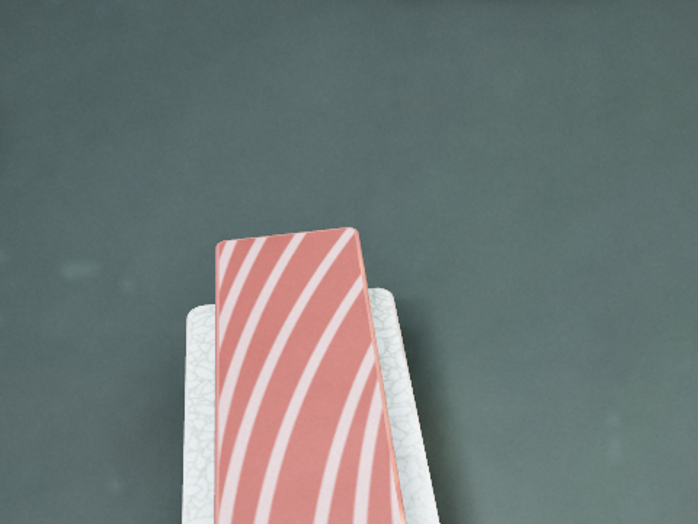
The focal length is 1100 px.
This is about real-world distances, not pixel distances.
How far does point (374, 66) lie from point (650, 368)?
12.9cm

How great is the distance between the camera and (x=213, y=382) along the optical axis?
178 millimetres

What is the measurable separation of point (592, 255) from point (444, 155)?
0.163 feet

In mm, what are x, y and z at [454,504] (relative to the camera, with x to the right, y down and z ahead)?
(18, 40, 182)

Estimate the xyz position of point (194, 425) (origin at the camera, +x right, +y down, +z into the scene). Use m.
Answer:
(-0.024, 0.025, 0.171)

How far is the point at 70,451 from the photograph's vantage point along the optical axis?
0.196 metres

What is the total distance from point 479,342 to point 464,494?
0.037m

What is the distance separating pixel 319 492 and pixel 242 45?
0.190 meters

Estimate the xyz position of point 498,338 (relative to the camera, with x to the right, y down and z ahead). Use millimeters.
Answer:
(29, 15, 212)

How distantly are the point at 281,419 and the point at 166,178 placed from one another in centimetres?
11.8

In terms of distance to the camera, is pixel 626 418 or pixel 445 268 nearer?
pixel 626 418

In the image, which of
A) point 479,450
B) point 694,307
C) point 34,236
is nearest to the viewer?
point 479,450

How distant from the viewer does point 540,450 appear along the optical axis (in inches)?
7.48

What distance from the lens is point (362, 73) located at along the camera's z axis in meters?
0.295

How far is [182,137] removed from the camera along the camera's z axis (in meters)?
0.274

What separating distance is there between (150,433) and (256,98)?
0.116 meters

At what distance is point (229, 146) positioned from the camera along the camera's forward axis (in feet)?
0.886

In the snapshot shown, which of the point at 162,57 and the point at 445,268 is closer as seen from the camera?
the point at 445,268

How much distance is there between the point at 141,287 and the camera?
23.0cm

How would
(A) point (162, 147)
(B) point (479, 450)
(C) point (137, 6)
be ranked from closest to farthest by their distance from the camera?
(B) point (479, 450) < (A) point (162, 147) < (C) point (137, 6)

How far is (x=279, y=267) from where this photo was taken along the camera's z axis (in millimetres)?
182

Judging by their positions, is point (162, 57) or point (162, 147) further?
point (162, 57)

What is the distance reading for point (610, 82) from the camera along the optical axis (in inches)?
11.28
